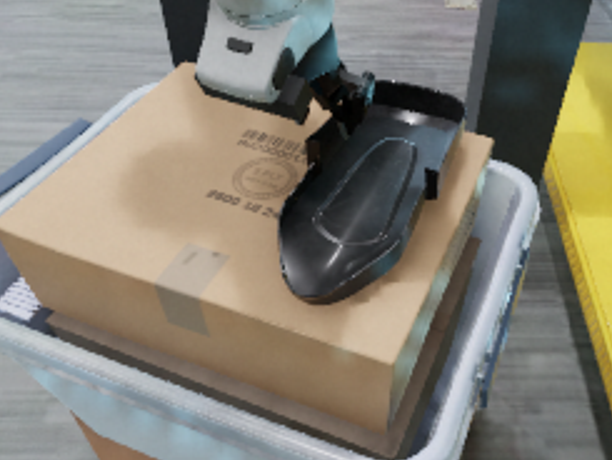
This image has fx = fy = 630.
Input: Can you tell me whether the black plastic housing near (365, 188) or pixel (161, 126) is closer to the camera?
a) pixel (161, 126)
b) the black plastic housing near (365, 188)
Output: b) the black plastic housing near (365, 188)
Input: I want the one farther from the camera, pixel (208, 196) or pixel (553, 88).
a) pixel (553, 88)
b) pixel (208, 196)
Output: a) pixel (553, 88)
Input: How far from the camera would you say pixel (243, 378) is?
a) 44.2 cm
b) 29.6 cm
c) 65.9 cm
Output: c) 65.9 cm
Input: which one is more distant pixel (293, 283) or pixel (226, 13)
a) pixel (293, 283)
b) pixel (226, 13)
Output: a) pixel (293, 283)
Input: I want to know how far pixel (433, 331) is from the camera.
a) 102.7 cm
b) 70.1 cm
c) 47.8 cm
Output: b) 70.1 cm
